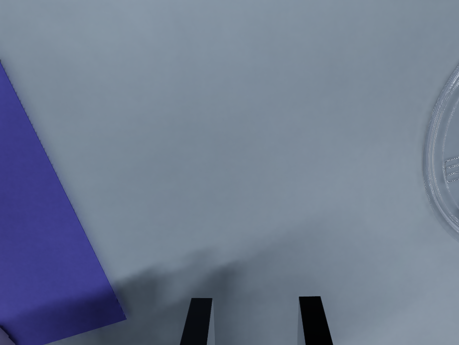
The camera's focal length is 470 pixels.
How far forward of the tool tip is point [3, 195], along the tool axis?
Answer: In the gripper's forward direction, the gap from the tips to point [3, 195] measures 50 millimetres.
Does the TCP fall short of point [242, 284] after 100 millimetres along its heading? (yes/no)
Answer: No
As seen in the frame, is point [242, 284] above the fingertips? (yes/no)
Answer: Yes.
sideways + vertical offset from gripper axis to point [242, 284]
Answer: To line the gripper up with point [242, 284] in its own frame, it should move 7 millimetres left and 30 millimetres down.
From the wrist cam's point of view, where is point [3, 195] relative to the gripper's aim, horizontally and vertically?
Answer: The gripper is lined up with point [3, 195] once it moves 105 millimetres left and 24 millimetres up.
